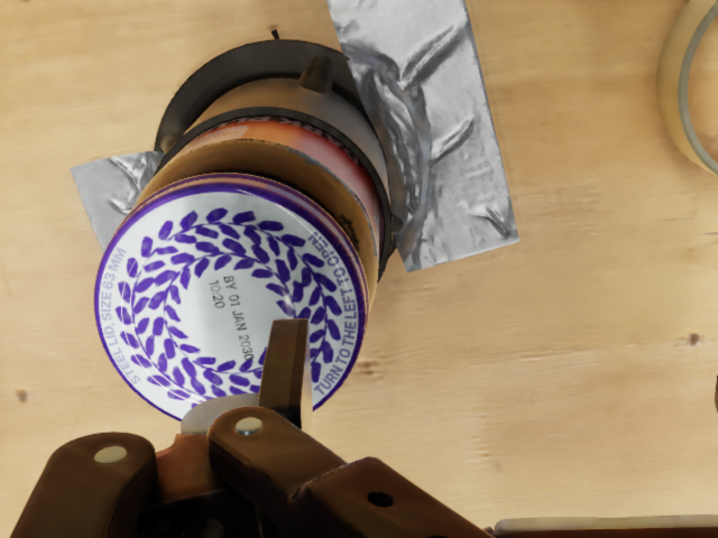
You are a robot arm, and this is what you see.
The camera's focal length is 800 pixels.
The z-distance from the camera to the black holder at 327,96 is 0.28 metres.
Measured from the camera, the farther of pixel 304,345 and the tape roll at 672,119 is the tape roll at 672,119.
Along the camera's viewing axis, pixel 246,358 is 0.20 metres out.
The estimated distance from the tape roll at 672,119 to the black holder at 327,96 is 0.13 metres.
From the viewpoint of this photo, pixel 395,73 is 0.30 metres away.
